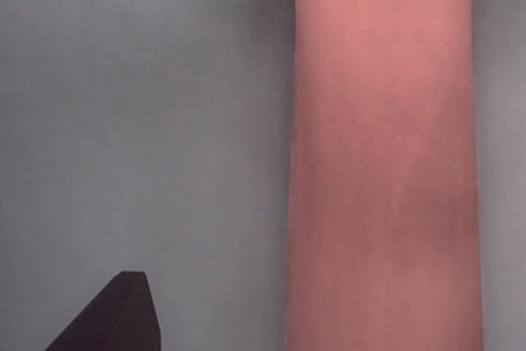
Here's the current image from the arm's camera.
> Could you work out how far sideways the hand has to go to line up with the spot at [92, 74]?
0.046 m to the left
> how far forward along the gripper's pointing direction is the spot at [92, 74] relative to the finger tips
0.037 m
